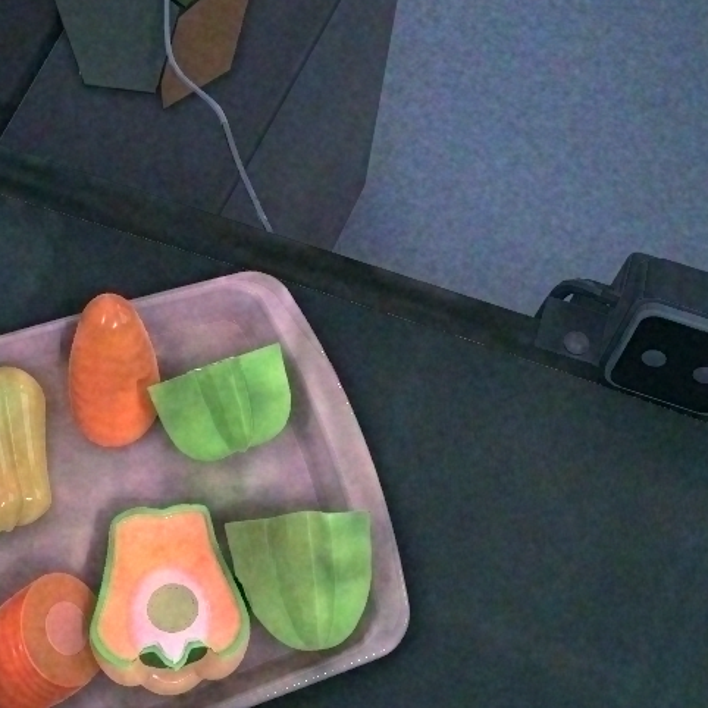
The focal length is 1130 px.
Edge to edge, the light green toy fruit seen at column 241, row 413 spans 31 millimeters.
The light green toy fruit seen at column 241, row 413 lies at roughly 369 millimeters from the camera.
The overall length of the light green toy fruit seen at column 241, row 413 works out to 45 millimeters.
